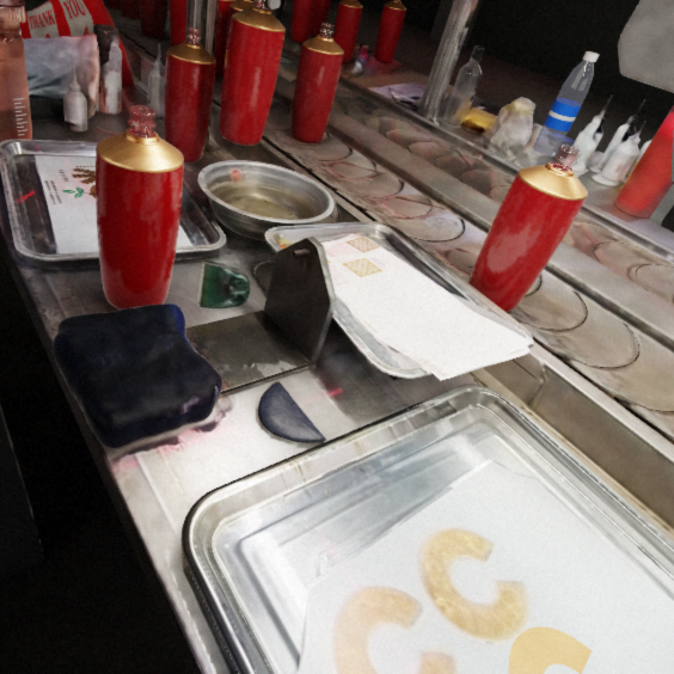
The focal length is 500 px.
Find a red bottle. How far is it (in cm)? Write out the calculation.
Location: (245, 75)
Edge pixels: (224, 62), (278, 71)
Span in the image = √((278 - 224)² + (71 - 62)²) = 55 px
Real span ≈ 8.0 cm
Depth = focal length · real span / span in the image = 500 · 8.0 / 55 = 72.7 cm
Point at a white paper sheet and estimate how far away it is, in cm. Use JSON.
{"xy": [388, 306], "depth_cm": 57.5}
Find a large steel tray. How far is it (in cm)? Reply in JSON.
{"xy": [240, 547], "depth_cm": 36.6}
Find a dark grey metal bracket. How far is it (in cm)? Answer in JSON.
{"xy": [283, 322], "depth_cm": 56.3}
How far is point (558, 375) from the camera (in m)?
0.56
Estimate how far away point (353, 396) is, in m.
0.52
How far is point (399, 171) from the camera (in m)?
0.97
